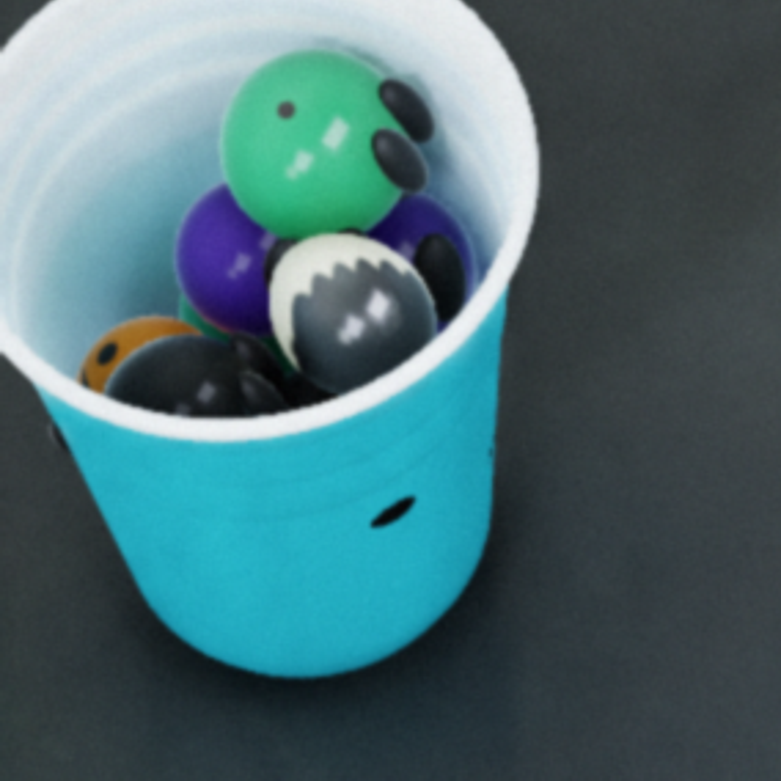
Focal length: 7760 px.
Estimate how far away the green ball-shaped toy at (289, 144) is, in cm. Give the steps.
Physical span ≈ 3.3 cm
Endpoints: (220, 144), (415, 144)
Apparent span = 415 - 220 = 195 px
Distance = focal length * physical span / apparent span = 7760 * 3.3 / 195 = 131.3 cm
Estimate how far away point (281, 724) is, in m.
1.330
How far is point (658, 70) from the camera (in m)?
1.403
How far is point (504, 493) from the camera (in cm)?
135.5
